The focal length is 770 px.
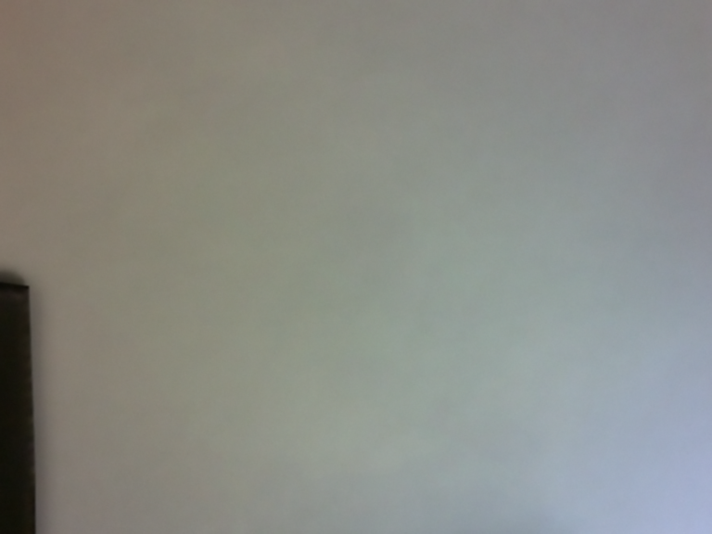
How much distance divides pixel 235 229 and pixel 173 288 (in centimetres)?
2.8

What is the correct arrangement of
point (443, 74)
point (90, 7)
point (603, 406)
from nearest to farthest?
point (90, 7) → point (443, 74) → point (603, 406)

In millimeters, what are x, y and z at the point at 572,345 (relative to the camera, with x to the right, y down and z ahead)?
(80, 29, 284)

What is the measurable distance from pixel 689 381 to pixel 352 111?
17.1 centimetres

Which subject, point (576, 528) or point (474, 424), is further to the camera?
point (576, 528)

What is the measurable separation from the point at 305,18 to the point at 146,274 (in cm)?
9.3

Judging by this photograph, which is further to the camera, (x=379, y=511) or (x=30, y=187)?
(x=379, y=511)

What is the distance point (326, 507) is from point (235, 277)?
9.5cm

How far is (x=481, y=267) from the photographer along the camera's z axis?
26.7cm

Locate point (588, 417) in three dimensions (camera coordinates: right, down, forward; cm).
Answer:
(8.9, 5.8, 29.6)

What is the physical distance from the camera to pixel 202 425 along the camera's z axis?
26.3 centimetres

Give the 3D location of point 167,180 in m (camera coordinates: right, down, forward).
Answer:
(-0.058, -0.027, 0.236)

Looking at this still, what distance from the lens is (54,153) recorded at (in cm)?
22.7

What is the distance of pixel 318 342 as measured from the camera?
26.3 cm

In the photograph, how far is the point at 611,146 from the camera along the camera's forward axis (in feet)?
0.865

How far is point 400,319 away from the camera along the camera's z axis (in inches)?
10.49

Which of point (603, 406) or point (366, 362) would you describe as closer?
point (366, 362)

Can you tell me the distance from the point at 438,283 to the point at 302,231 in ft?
0.168

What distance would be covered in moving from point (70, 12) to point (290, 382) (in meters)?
0.134

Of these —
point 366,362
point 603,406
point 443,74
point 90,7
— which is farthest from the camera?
point 603,406

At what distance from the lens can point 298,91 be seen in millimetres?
236

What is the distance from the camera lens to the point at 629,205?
0.272m

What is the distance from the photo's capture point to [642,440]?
0.304 metres
